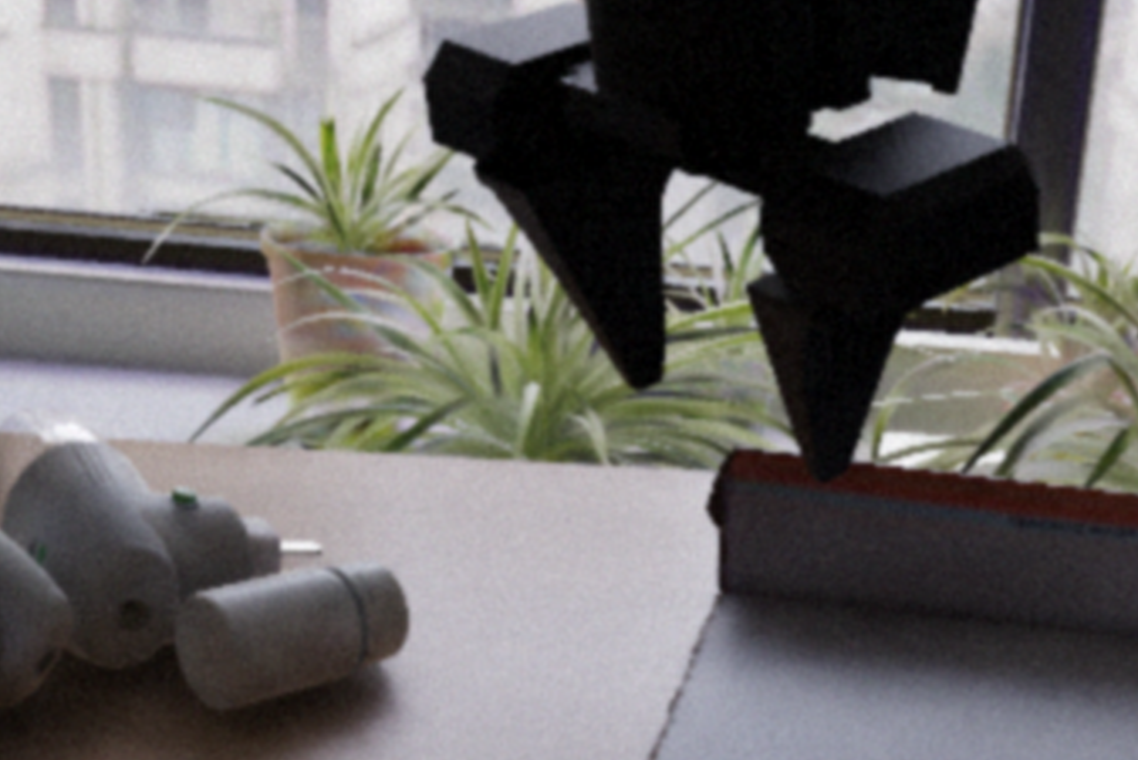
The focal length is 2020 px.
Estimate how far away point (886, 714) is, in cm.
58.7
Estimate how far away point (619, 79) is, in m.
0.502
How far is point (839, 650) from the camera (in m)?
0.630
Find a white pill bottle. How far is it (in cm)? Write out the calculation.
Position in the image: (295, 646)
Opposite edges: (179, 659), (357, 614)
Size in the image = sqrt((357 - 179)**2 + (659 - 614)**2) = 184 px
Actual size ~ 4.9 cm
Distance = focal length * actual size / size in the image = 2020 * 4.9 / 184 = 53.8 cm
